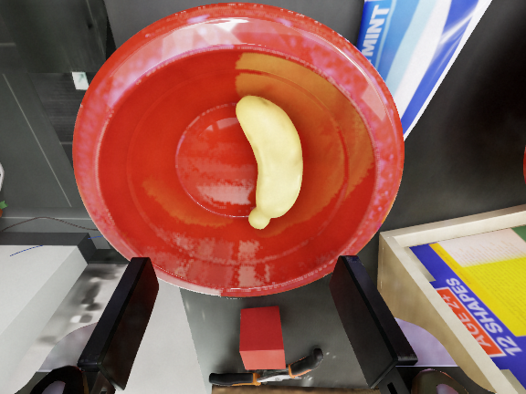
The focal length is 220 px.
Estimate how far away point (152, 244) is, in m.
0.153
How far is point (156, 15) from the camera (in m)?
0.119
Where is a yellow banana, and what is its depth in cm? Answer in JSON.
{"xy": [262, 134], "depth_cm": 12.7}
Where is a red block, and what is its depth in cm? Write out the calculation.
Location: (259, 341)
Edge pixels: (240, 340), (282, 337)
Apparent size = √((282 - 240)² + (340 - 337)²) = 42 px
Physical size ≈ 4.6 cm
Distance from the camera = focal length · physical size / apparent size = 220 · 4.6 / 42 = 24.1 cm
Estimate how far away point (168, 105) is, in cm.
11.7
